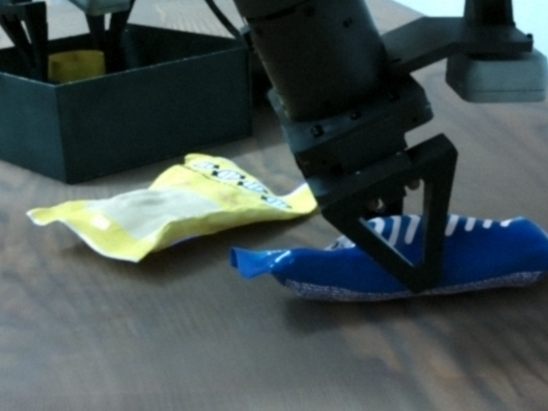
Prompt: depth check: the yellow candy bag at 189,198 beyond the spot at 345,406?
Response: yep

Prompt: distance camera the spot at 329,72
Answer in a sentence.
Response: It's 515 mm away.

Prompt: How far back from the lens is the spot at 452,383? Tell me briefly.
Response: Somewhere near 506 mm.

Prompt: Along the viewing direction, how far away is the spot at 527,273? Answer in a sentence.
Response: I'd estimate 585 mm.

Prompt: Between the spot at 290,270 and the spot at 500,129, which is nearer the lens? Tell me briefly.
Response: Closer: the spot at 290,270

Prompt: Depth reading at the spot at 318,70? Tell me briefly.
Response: About 515 mm.

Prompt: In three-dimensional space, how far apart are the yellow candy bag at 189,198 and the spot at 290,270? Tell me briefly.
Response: Somewhere around 161 mm.

